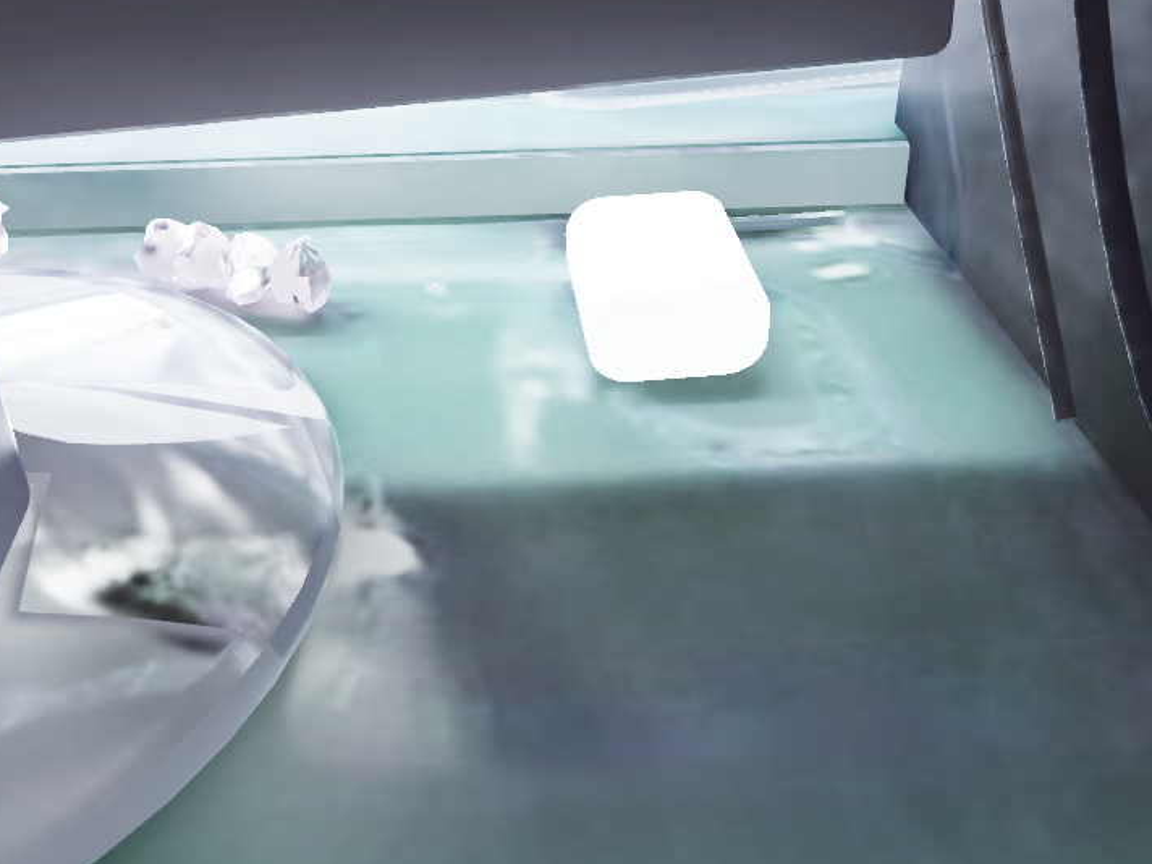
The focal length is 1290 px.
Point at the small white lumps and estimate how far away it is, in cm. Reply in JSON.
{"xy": [186, 254], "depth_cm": 31.5}
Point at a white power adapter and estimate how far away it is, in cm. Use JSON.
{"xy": [681, 269], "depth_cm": 28.1}
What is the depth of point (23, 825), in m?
0.179
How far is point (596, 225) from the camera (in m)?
0.302
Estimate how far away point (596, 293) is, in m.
0.280
